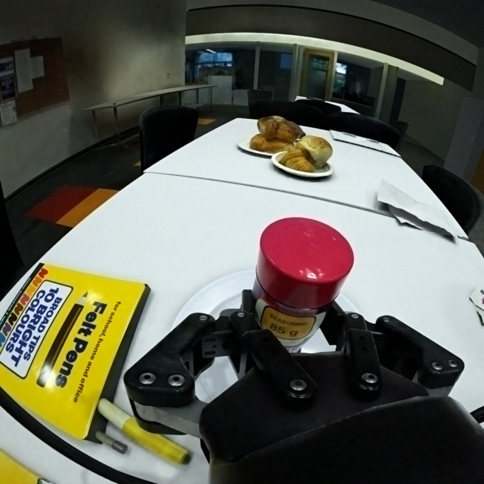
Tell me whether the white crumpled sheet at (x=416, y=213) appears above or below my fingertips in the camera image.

Above.

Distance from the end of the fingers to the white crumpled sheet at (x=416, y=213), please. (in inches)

16.0in.

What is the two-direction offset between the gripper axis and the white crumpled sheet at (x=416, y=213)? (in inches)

12.6in right and 2.3in up.

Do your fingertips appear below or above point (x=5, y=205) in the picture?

Below.

